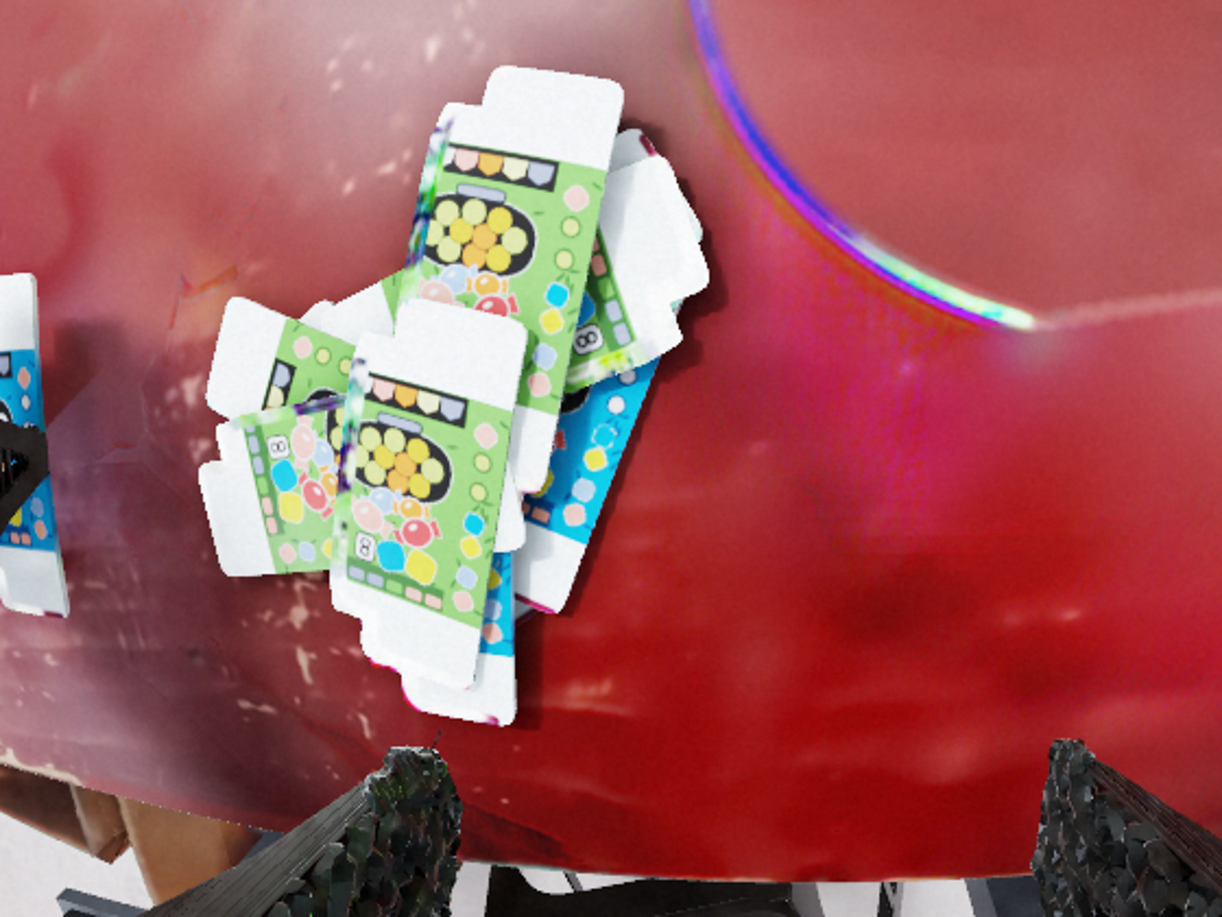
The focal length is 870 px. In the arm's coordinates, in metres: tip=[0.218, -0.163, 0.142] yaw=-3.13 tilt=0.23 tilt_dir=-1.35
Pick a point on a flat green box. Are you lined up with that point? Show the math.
Flat green box: at (256, 492)
Spot straight below the gripper: (768, 476)
Offset right in the image: about -0.185 m
Offset up in the image: about -0.005 m
Image right, in the arm's axes = (cos(yaw), sin(yaw)) = (cos(-3.13), sin(-3.13)) = (-1.000, -0.012)
Image up, in the arm's axes = (-sin(yaw), cos(yaw)) = (0.012, -1.000)
Move = offset right * image right + offset up * image up = -0.185 * (-1.000, -0.012) + (-0.005) * (0.012, -1.000) = (0.185, 0.007) m
New position = tip + move = (0.218, -0.163) + (0.185, 0.007) = (0.403, -0.156) m
Distance to move = sqrt(0.185^2 + 0.007^2) = 0.185 m
Lined up (within 0.02 m)? 0.185 >= 0.02, so no
